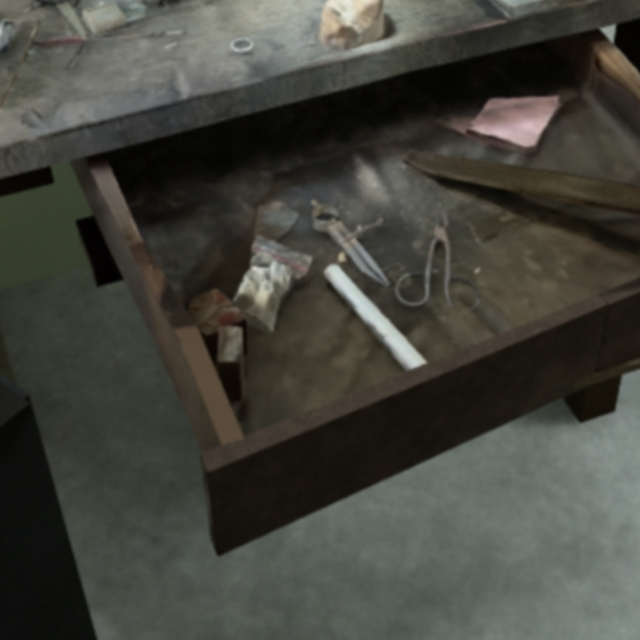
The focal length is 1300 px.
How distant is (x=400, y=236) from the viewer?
3.697ft

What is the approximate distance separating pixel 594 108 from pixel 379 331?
355mm

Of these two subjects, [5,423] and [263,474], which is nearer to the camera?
[5,423]

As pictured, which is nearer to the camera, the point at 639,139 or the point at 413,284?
the point at 413,284

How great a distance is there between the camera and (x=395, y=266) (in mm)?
1102

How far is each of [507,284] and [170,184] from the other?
1.047ft

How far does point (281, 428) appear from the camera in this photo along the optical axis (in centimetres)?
90.2

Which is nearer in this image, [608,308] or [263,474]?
[263,474]

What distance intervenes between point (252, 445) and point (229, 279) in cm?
23.5

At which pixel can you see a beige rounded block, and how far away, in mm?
(355, 12), 1128 mm

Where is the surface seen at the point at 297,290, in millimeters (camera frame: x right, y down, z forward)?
(-19, -24, 1084)

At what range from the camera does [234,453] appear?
0.89 meters

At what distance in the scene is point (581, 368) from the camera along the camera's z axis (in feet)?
3.35

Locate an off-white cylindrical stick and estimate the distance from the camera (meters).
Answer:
[368,311], 1.054 meters

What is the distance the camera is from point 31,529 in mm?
945

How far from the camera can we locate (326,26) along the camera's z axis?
3.723ft

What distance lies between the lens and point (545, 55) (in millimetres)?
1292

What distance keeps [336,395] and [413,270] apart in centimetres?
15.0

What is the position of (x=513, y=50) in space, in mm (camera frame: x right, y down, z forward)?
(196, -273, 1305)
